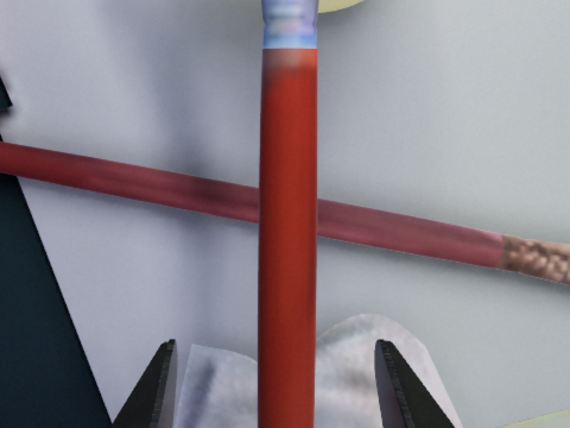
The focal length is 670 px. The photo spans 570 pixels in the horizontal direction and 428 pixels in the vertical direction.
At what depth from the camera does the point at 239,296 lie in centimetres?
15.7

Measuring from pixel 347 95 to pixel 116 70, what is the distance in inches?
2.10

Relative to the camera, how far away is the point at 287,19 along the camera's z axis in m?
0.10

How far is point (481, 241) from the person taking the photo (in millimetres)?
151

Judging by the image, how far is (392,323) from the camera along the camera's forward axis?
0.16m

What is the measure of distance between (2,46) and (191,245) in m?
0.06

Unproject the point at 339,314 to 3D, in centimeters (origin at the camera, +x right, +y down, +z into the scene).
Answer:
(1.3, 2.4, 15.9)

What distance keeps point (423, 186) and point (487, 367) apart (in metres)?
0.05

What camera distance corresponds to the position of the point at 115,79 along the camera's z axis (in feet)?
0.50

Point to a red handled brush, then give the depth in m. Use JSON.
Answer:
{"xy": [284, 50], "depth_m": 0.101}

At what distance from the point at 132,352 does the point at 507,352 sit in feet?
0.29

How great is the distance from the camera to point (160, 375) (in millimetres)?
104

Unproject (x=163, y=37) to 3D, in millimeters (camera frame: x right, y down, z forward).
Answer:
(-28, -40, 153)

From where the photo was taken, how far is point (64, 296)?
6.11 inches

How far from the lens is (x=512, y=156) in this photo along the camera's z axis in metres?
0.16
